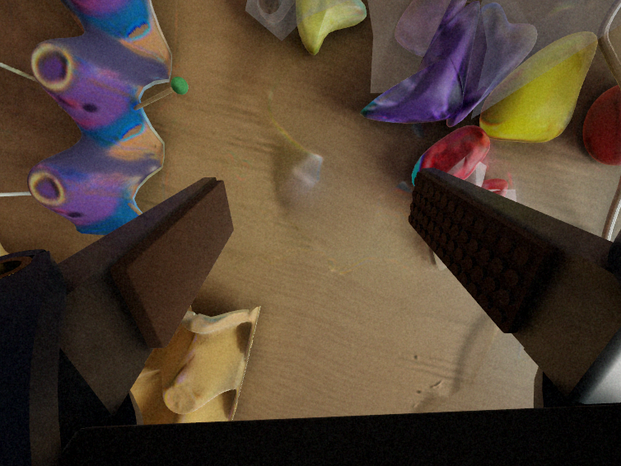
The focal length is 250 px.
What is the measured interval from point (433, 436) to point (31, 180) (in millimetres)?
169

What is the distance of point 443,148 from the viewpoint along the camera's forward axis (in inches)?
5.32

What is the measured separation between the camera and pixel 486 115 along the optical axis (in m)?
0.14

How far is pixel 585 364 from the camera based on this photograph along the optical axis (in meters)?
0.04

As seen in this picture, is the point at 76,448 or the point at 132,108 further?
the point at 132,108

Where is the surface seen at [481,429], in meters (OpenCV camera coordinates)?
(0.013, 0.014, 0.018)

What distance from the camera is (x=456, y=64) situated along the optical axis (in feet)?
0.39

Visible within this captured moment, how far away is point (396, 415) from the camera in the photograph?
19 mm

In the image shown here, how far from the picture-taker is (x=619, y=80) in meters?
0.12

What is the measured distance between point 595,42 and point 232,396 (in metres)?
0.29

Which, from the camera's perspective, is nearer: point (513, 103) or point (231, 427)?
point (231, 427)

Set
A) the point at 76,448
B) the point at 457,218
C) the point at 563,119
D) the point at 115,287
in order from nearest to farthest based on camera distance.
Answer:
1. the point at 76,448
2. the point at 115,287
3. the point at 457,218
4. the point at 563,119

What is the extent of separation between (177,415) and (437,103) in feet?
0.77

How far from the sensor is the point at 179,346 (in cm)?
15.1

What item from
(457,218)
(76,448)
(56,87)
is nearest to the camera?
(76,448)

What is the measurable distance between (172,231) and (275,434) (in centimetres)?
4.8

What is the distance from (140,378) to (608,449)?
0.21 metres

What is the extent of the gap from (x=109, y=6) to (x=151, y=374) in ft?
0.68

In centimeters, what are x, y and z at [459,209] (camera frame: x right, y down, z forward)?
(3.7, -0.6, 6.1)

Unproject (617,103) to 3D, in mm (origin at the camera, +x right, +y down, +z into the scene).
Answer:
(166, -70, 133)

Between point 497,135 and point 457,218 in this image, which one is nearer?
point 457,218

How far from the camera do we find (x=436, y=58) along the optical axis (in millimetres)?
120

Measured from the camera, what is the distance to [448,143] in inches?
5.31
